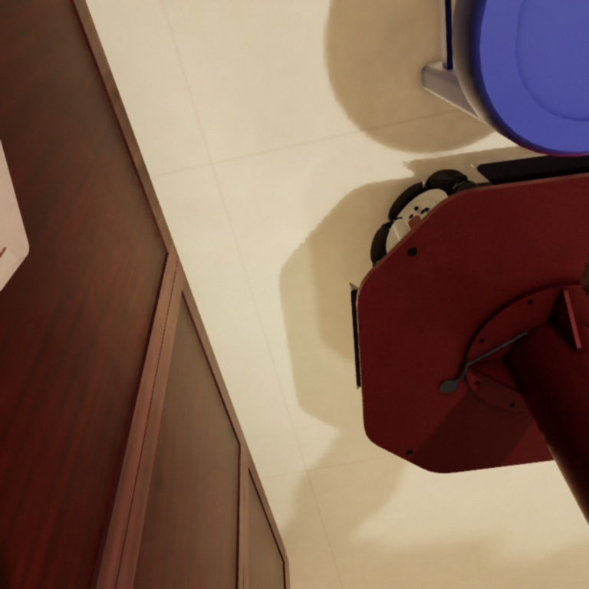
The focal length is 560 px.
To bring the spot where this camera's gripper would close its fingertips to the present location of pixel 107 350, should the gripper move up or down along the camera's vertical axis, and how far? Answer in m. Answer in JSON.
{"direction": "down", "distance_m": 0.073}

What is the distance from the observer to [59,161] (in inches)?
22.89

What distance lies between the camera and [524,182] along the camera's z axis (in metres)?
0.688

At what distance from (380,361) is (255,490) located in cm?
62.3

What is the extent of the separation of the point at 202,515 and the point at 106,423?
0.347m

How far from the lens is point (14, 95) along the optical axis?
0.512 m

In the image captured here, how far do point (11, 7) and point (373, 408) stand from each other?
70.6cm

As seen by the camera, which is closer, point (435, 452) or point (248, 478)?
point (435, 452)

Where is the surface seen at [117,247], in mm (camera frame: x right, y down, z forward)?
(-221, -59, 704)

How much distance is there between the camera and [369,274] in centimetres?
75.1

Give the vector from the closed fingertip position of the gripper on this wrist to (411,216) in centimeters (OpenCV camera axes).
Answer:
(17.9, -10.7, 79.9)

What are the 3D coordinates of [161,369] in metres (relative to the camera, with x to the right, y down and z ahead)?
(-0.182, 0.102, 0.771)

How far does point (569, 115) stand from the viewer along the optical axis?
58.8 cm

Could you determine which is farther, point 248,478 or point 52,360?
point 248,478

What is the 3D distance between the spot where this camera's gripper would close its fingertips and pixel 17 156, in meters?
0.504

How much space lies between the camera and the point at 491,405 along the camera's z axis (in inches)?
36.07

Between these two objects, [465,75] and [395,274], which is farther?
[395,274]

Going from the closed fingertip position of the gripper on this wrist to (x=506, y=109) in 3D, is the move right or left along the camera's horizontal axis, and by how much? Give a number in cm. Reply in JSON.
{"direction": "right", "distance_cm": 21.5}

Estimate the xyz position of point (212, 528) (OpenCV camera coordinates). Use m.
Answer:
(-0.131, 0.370, 0.893)

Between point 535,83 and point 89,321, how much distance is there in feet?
1.684

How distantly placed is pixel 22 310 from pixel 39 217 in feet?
0.336

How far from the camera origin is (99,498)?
532mm

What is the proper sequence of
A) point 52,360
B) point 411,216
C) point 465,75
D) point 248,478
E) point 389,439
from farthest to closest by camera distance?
1. point 248,478
2. point 389,439
3. point 411,216
4. point 465,75
5. point 52,360

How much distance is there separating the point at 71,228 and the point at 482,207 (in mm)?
478

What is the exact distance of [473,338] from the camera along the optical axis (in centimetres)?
81.8

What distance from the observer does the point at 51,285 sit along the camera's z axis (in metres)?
0.516

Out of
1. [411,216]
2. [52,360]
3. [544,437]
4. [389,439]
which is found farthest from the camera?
[389,439]
